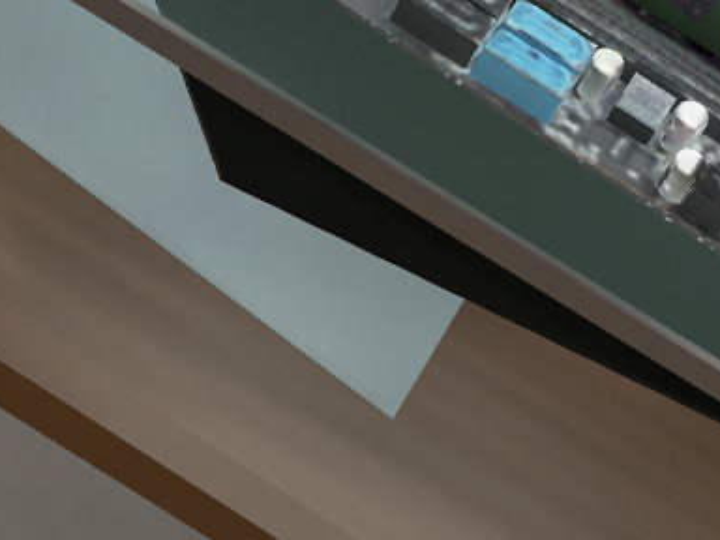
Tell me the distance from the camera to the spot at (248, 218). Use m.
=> 0.600
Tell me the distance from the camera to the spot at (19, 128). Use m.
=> 0.595
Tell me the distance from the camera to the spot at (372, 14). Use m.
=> 0.504
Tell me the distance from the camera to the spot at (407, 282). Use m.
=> 0.603
